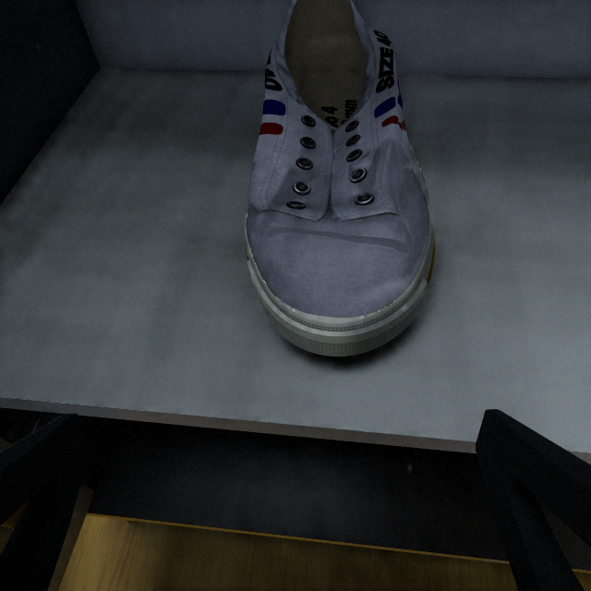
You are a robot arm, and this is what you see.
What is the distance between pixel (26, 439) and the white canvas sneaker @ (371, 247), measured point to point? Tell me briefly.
About 13.8cm apart.
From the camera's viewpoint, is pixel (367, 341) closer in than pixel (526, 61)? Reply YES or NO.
YES
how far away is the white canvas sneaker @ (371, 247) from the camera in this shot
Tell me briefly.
Roughly 18.4cm from the viewpoint.
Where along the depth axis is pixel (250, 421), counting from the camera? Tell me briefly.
Around 18.9cm.
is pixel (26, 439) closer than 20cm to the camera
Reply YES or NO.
YES
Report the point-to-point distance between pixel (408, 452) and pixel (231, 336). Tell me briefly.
~23.9cm
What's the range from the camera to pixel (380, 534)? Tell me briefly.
Pixel (380, 534) sits about 34.2cm away.
